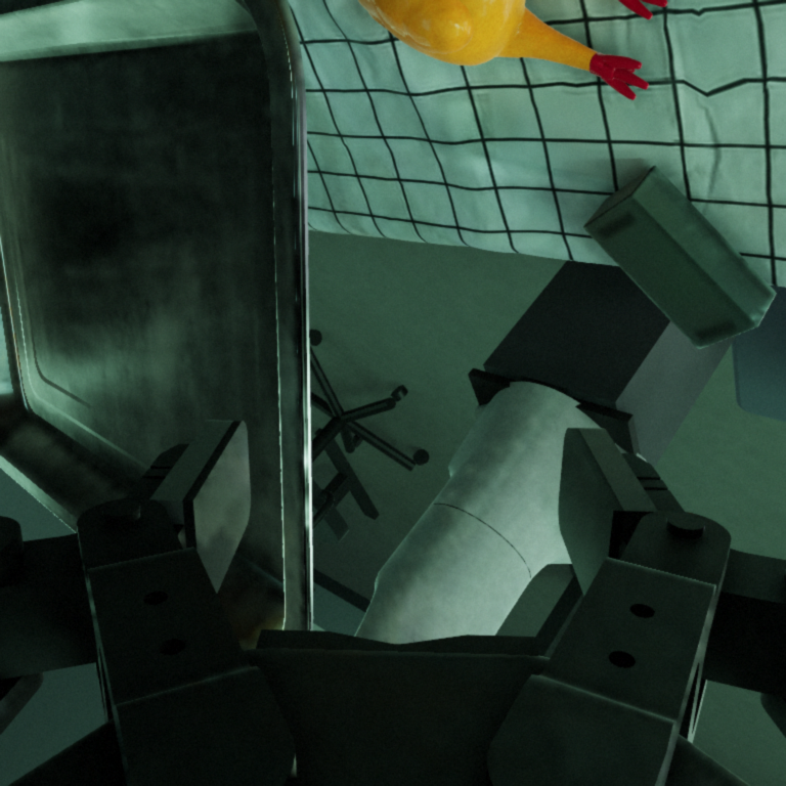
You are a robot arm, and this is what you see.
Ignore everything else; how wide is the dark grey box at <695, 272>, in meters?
Roughly 0.056 meters.
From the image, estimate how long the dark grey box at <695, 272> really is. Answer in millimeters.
Roughly 116 millimeters.
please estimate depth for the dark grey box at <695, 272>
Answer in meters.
Roughly 0.468 meters.
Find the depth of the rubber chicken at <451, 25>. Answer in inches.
Roughly 16.2 inches.
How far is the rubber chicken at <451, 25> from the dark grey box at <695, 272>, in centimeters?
Roughly 20.0 centimeters.
